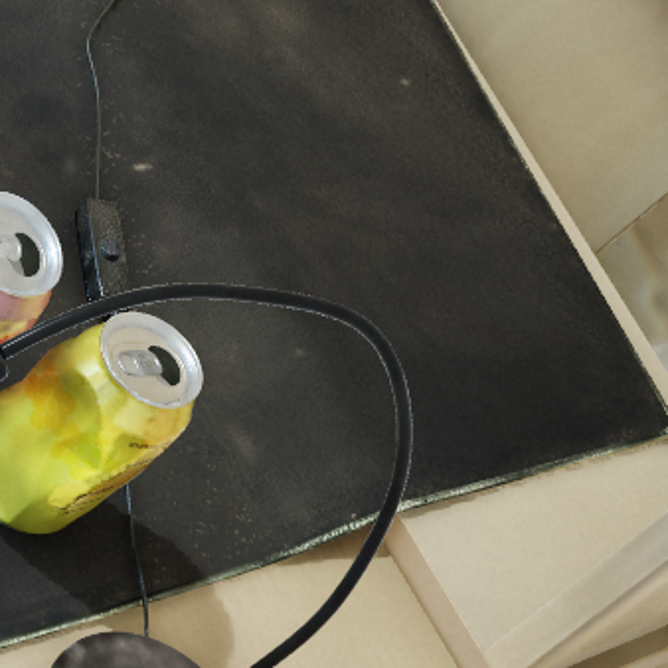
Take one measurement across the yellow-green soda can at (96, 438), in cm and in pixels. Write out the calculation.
True size: about 7.3 cm
Edge pixels: (36, 363), (130, 481)
Apparent size = sqrt((130 - 36)^2 + (481 - 363)^2) = 151 px
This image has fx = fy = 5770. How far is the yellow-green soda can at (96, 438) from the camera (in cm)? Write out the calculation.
Distance = focal length * true size / apparent size = 5770 * 7.3 / 151 = 278.9 cm
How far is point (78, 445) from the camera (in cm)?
265.9
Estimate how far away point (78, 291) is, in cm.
282.6
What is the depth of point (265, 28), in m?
2.982
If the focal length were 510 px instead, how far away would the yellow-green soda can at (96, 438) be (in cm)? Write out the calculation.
Distance = focal length * true size / apparent size = 510 * 7.3 / 151 = 24.7 cm
